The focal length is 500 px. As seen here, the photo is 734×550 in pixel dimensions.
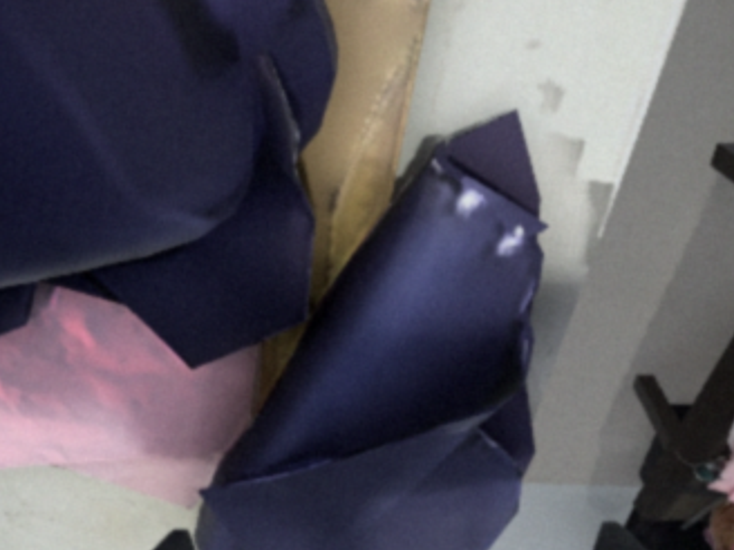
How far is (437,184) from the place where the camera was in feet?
0.338

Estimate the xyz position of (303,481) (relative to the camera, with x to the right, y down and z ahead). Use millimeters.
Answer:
(-19, 64, 151)

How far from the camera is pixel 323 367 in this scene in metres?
0.132

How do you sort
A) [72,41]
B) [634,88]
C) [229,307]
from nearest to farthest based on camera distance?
[72,41] → [634,88] → [229,307]

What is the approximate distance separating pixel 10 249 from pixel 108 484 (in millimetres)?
124

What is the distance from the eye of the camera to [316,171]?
4.57 inches

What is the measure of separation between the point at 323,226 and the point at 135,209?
0.132 ft

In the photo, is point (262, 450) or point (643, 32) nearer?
point (643, 32)

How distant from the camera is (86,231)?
0.355 feet

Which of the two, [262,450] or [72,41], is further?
[262,450]

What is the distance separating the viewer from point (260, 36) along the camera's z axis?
0.090 m

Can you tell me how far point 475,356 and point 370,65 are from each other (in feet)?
0.230

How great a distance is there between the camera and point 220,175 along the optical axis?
4.03 inches

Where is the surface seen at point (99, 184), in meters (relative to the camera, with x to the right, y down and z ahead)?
(-0.050, -0.017, 0.100)

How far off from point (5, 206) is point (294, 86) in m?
0.062

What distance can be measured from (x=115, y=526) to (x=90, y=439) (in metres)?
0.064

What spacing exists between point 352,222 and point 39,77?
0.208 ft

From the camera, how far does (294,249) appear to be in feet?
0.397

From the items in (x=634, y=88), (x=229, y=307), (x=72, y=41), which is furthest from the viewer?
(x=229, y=307)

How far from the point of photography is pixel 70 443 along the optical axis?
0.177 m

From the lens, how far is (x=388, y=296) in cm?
11.7

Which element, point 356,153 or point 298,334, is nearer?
point 356,153

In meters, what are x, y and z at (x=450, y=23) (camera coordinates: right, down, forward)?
(0.017, -0.050, 0.104)
